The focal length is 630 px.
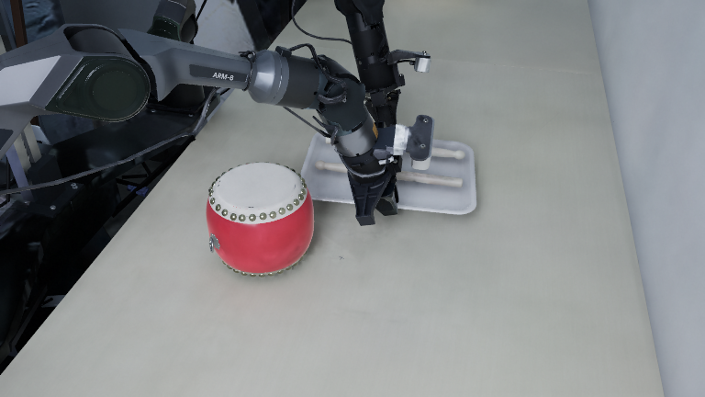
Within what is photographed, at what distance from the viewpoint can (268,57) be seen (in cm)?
65.5

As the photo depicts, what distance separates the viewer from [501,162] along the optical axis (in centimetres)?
102.9

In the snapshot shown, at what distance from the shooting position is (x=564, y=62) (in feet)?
4.419

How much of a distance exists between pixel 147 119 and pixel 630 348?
81.4cm

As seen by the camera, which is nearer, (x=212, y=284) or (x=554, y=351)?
(x=554, y=351)

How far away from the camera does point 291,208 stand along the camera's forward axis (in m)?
0.756

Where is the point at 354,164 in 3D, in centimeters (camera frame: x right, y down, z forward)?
(0.3, -4.3, 78.6)

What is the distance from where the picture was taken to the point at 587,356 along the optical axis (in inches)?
27.84

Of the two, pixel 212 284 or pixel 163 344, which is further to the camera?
pixel 212 284

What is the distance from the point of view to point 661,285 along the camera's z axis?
0.729 m

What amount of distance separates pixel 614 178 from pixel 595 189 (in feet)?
0.166

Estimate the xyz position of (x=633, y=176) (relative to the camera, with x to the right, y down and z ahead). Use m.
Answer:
(0.415, -0.032, 0.925)

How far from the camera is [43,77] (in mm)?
534

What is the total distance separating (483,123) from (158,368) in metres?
0.708

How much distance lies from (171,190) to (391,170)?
36.0cm

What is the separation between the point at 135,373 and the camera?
68.2cm

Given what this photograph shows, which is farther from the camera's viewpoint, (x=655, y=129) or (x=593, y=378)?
(x=655, y=129)

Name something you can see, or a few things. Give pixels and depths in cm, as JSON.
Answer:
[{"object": "wooden drumstick", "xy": [430, 179], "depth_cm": 94.1}, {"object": "red drum", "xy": [264, 240], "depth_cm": 75.1}]
